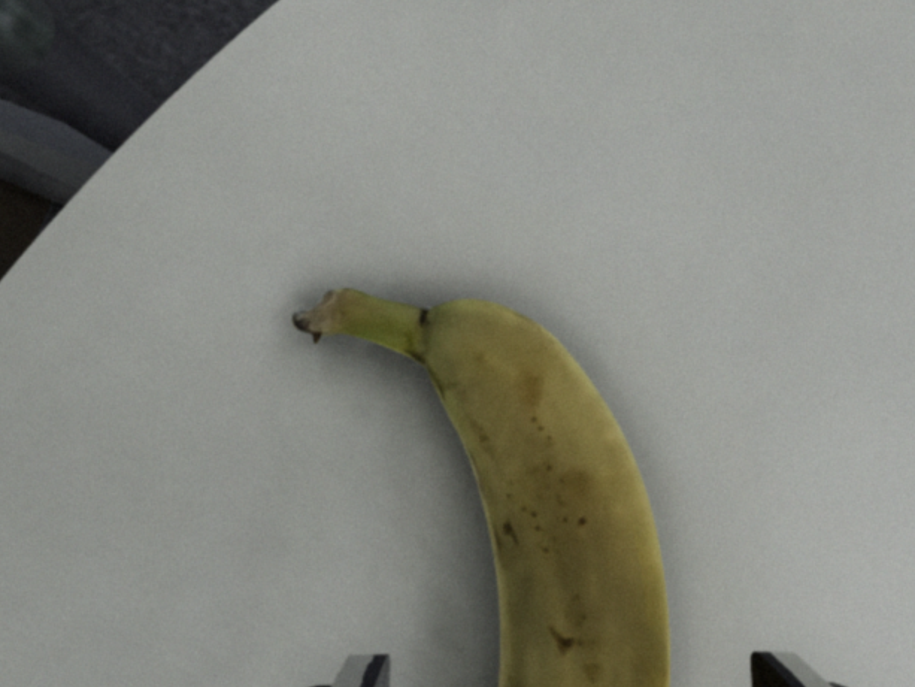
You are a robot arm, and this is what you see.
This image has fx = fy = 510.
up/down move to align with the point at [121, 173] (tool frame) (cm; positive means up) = 12.2
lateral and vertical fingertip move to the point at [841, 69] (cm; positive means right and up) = [9.1, 15.5]
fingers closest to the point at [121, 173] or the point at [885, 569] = point at [885, 569]
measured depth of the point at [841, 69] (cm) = 15.6
